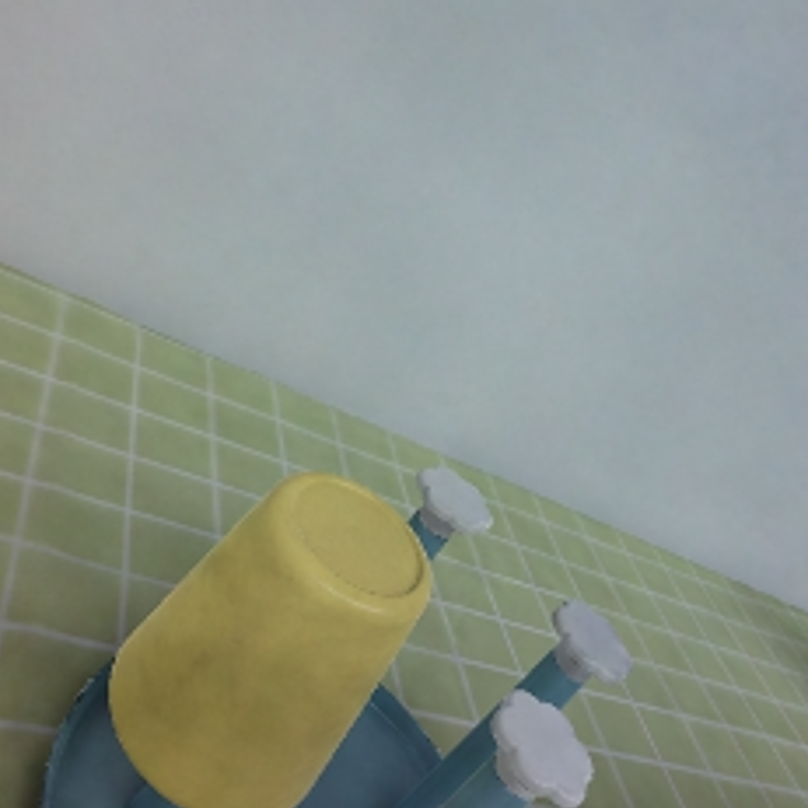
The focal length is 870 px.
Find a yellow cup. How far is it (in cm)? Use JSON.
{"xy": [250, 736], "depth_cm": 24.0}
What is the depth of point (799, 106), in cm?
57.0
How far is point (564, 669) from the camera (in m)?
0.295
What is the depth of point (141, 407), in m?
0.478
